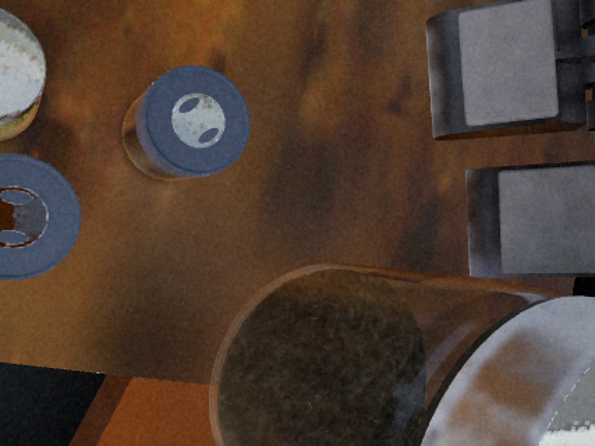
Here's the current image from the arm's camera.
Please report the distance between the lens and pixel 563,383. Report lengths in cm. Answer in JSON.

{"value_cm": 8.5}

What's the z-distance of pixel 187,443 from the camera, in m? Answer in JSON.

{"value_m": 1.002}

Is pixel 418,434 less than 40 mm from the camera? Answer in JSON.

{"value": false}

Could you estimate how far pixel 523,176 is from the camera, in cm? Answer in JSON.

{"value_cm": 14.6}

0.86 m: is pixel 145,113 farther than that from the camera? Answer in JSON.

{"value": false}

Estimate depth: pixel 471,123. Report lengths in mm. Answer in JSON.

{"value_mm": 134}

